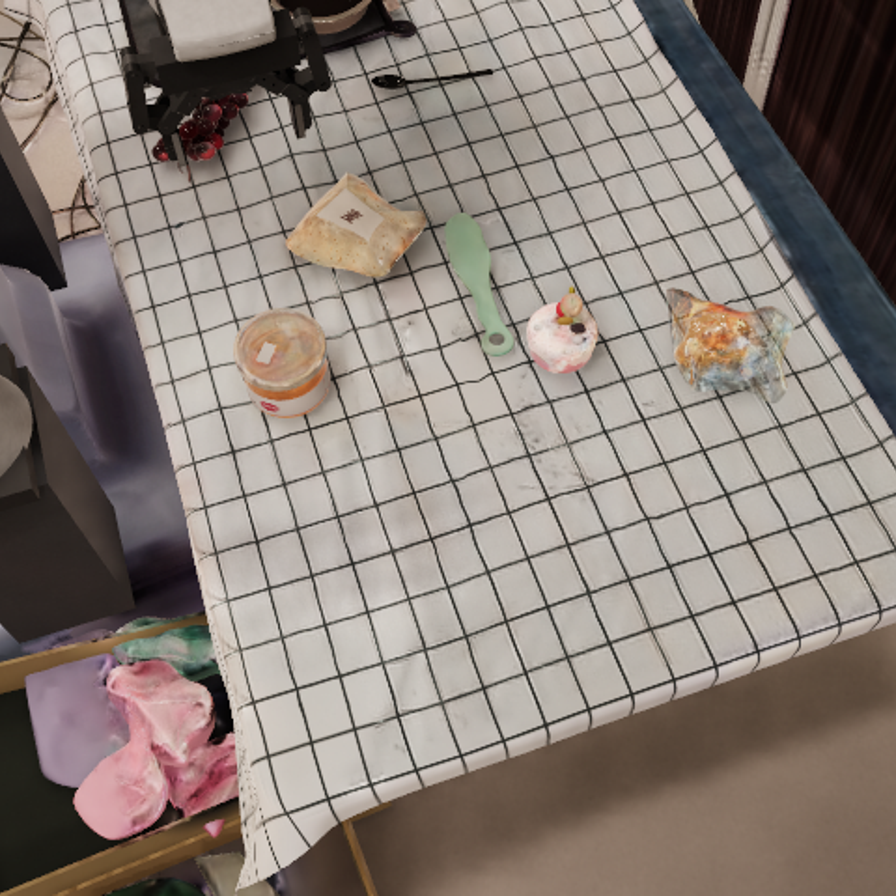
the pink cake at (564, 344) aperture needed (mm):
69
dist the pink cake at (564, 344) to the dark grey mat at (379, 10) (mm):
528
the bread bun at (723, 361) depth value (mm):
1107
